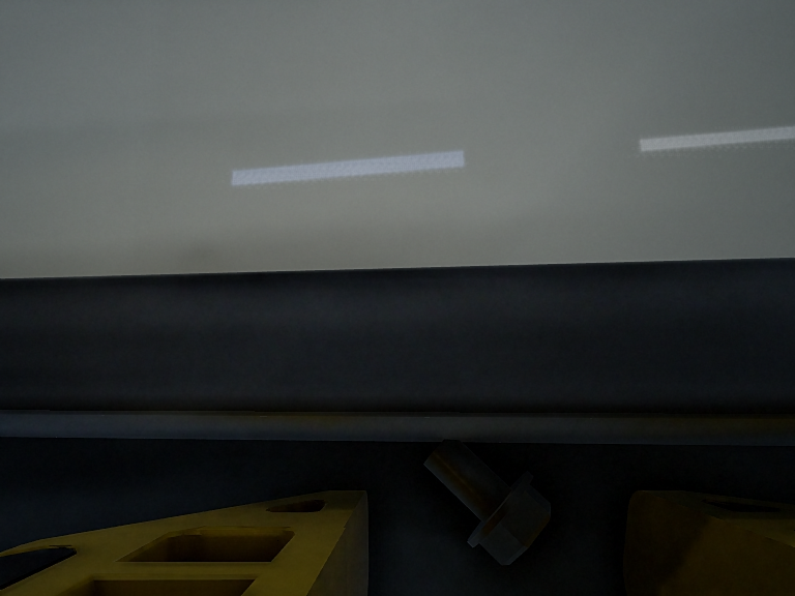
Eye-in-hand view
**How far ahead of your fingertips is the point at [96, 447], counting only the way the gripper faces?**
Something like 2.0 cm.

**How far left or right of the fingertips is the point at [96, 447]?**
Looks like 6.3 cm to the left.

**please estimate depth for the point at [24, 444]**
9.2 cm from the camera.

**Gripper needs to face the point at [763, 448]. What's the shift across and up/down?**
Move the gripper 3.9 cm to the right and 0.8 cm up.

